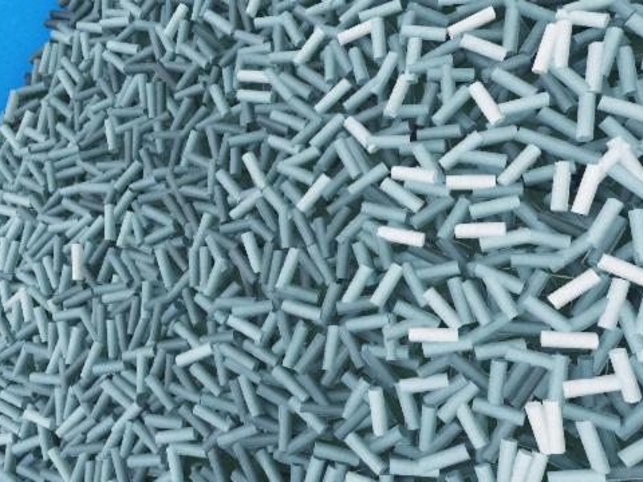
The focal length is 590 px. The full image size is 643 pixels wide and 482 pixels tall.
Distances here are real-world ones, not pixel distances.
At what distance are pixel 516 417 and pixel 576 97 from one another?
5.9 centimetres

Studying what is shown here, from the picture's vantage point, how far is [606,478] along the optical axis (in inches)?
3.98

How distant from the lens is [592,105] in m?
0.108

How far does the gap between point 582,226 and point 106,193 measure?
0.350ft

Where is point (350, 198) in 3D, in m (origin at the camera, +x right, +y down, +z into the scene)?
(0.006, -0.008, 0.118)

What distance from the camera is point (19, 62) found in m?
0.159

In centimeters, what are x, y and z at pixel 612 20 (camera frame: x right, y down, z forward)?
(5.2, -4.0, 11.0)

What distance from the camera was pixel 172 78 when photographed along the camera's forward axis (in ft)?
0.462

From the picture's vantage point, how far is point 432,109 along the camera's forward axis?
0.383 ft

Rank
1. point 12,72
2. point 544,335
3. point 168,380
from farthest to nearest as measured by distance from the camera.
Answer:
point 12,72
point 168,380
point 544,335

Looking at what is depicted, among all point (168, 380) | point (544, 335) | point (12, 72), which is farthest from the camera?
point (12, 72)

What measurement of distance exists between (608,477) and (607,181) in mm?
50

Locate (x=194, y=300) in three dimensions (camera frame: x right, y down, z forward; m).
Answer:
(-0.027, 0.013, 0.126)

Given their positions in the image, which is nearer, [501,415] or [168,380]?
[501,415]

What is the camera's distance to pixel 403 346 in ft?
0.367

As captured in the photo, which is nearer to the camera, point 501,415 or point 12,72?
point 501,415

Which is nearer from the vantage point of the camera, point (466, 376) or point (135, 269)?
point (466, 376)

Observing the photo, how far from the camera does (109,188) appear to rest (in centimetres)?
14.0

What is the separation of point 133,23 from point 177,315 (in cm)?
7.7

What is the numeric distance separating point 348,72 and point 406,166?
0.024m

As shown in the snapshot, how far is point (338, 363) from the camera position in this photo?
0.114 meters

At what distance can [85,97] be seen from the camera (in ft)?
0.492
